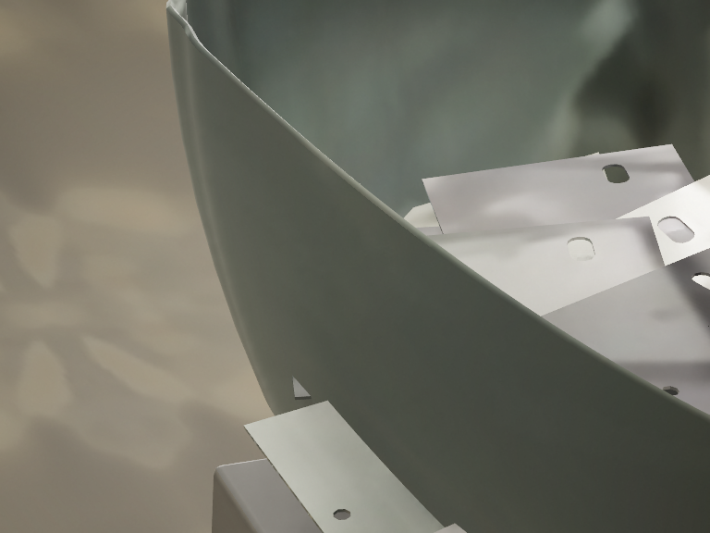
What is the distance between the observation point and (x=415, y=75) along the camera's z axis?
74.6 centimetres

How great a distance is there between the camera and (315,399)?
24.04 inches

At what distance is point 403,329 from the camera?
0.544 meters

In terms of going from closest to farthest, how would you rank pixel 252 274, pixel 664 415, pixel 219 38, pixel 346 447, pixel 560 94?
pixel 664 415, pixel 346 447, pixel 252 274, pixel 219 38, pixel 560 94

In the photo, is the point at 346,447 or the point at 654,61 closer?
the point at 346,447

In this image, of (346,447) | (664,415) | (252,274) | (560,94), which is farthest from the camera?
(560,94)

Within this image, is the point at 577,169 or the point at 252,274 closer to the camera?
the point at 252,274

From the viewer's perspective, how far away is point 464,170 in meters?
0.756

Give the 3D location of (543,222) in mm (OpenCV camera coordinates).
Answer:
(51, -12, 683)

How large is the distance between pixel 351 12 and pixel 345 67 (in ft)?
0.053

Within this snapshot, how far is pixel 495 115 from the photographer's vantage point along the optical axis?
76.2 cm

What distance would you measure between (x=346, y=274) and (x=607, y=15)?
24.2 centimetres

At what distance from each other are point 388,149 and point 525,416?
243 mm

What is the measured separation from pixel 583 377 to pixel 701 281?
0.509 ft

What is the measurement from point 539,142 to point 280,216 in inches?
7.69

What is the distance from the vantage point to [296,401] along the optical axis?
0.629 metres

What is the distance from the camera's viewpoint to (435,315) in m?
0.530

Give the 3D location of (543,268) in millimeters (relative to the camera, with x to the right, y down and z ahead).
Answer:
(47, 1, 628)

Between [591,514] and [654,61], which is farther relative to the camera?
[654,61]

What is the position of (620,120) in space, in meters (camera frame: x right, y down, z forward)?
(0.083, -0.046, 0.782)

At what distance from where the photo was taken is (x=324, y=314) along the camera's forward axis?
0.582 m

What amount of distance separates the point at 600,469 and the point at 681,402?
3.1 cm

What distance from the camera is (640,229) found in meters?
0.641
